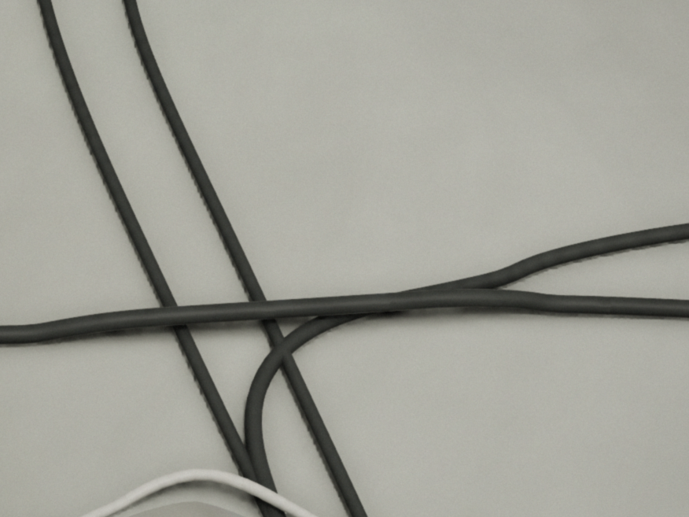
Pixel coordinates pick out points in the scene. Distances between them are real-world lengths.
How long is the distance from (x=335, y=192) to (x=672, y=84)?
0.428 feet

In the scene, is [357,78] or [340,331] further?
[357,78]

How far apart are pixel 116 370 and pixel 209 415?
0.031m

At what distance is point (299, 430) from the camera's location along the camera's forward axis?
847mm

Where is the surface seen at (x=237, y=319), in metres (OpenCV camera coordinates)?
(-0.032, 0.018, 0.863)

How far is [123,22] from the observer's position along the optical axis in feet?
3.157

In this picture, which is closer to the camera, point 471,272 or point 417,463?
point 417,463

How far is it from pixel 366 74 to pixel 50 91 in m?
0.105

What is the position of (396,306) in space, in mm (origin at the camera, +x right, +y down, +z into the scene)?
(15, 14, 873)

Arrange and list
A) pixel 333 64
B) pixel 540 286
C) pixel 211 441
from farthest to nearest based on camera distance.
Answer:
pixel 333 64, pixel 540 286, pixel 211 441

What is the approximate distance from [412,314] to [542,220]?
62mm

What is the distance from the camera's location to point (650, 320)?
0.895 metres

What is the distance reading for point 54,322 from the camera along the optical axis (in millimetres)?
856

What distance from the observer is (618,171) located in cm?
94.0

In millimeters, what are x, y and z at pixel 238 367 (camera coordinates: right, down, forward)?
(-31, 32, 861)

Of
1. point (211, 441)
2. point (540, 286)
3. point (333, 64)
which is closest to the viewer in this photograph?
point (211, 441)

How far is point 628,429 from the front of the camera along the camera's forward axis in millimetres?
863

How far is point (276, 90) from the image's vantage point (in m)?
0.948

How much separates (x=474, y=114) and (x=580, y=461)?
0.148 m

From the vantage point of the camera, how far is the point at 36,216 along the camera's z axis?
0.895 metres

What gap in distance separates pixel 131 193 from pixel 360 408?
0.109 meters

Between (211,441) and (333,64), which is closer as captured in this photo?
(211,441)

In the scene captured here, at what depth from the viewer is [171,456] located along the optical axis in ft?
2.739
